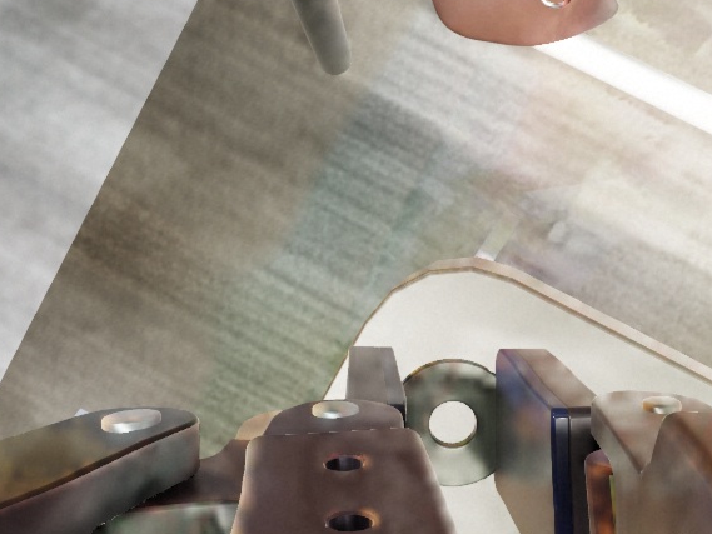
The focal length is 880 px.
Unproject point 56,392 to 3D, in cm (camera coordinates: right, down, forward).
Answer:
(-35.2, 14.7, 103.9)

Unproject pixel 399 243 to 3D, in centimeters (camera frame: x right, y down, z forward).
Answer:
(5.1, -2.7, 101.6)

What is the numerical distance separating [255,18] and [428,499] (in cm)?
102.8

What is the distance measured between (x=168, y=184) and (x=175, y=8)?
0.21 metres

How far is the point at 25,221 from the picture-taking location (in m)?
1.04

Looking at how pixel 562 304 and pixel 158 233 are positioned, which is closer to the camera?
pixel 562 304

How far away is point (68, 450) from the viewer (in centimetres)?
7.3

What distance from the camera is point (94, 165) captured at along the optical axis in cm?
103.7

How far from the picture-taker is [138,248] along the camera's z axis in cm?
103.3

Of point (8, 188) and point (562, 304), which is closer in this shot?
point (562, 304)

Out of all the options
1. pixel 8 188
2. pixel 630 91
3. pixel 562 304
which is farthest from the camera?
pixel 8 188

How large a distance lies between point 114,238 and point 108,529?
99.8 centimetres

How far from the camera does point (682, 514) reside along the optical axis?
5.7 centimetres

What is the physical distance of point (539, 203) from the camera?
100.6 cm

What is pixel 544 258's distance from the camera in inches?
39.61

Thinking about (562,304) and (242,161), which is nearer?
(562,304)

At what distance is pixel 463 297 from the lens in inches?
6.75

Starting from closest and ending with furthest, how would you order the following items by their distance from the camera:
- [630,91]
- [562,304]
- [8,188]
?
[562,304]
[630,91]
[8,188]

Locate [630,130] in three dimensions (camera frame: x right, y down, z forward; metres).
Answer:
(0.313, -0.156, 1.000)

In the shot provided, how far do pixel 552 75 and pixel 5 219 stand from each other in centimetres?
66.1

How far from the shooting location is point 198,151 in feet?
3.38

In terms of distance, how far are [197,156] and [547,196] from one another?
40.9 cm

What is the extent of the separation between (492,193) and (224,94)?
33.2 cm
